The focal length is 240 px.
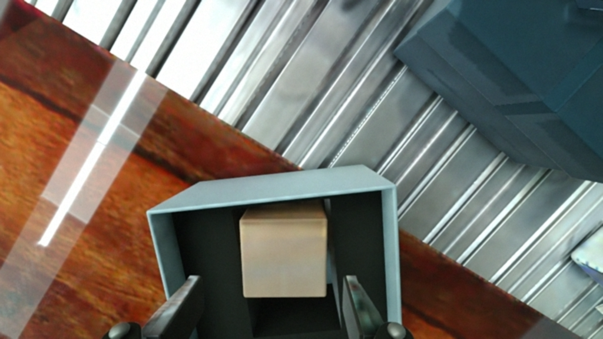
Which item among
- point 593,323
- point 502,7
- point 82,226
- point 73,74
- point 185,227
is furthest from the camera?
point 593,323

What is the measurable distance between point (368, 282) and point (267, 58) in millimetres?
187

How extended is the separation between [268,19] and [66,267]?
29.0 cm

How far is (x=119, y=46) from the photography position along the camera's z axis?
0.191 metres

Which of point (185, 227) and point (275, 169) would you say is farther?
point (275, 169)

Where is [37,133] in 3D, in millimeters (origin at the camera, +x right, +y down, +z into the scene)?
(-224, -31, 202)

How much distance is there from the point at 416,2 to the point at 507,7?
0.291ft

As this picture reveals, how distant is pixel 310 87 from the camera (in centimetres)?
19.7

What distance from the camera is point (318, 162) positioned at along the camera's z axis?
208 millimetres

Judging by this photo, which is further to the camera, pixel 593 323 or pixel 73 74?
pixel 593 323

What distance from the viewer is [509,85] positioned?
131mm

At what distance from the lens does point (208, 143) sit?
0.669 feet

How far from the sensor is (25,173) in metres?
0.208

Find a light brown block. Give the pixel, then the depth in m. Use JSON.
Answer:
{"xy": [280, 269], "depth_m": 0.157}

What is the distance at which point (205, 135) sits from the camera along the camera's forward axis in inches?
7.98

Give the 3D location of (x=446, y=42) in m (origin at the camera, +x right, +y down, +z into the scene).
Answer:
(0.083, -0.073, 0.136)

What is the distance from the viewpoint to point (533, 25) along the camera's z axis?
0.118 meters

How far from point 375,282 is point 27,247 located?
1.022 ft
